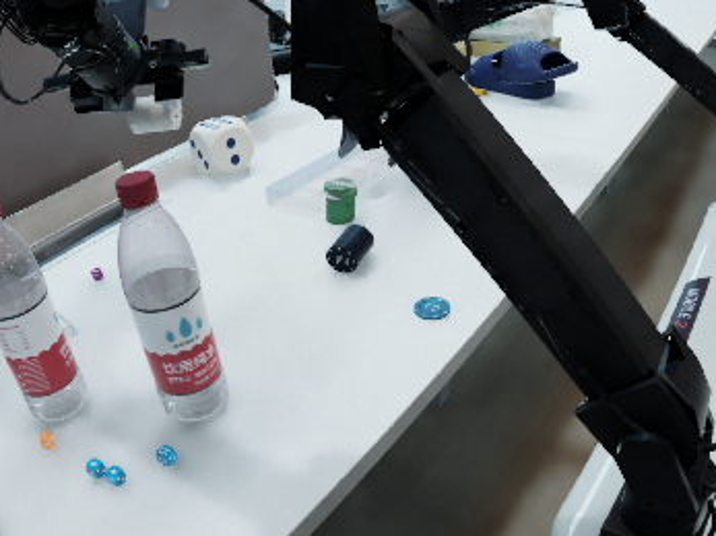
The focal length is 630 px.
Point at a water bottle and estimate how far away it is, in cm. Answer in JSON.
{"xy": [143, 238], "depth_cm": 44.0}
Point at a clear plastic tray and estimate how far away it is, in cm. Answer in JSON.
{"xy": [327, 182], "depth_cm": 80.0}
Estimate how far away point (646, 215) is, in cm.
233.2
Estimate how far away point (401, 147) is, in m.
0.315
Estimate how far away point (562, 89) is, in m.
1.304
